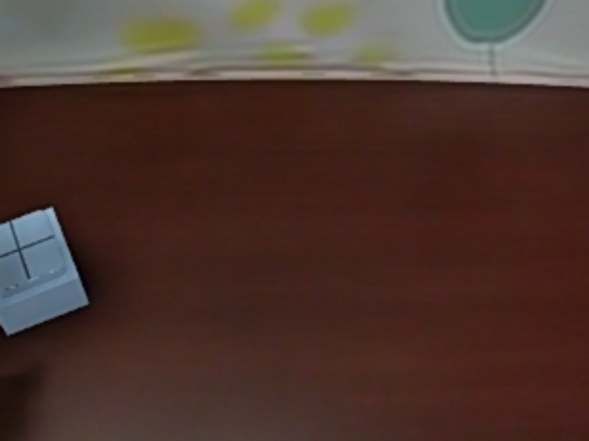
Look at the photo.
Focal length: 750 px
**Compute the norm of the vector from the light blue square brick seen at <37, 268> to the surface at <207, 356>.**
64 millimeters

**i need the depth for the surface at <379, 340>**
256 millimeters

**What's the distance to the light blue square brick seen at <37, 268> from the camera position?**
238 millimeters

**camera to the surface at <360, 230> longer than camera to the surface at <276, 398>? Yes or no?**
yes

**Please report the distance between the lens and the surface at <41, 275>.**
236 millimeters

**Quick sanity check: the surface at <69, 275> more than 100 millimeters out from the camera? Yes or no?**
yes

**Camera-to-surface at <46, 237> range?**
244 millimeters

**Along the viewing direction, how far away is the surface at <207, 356>?**
250 millimeters

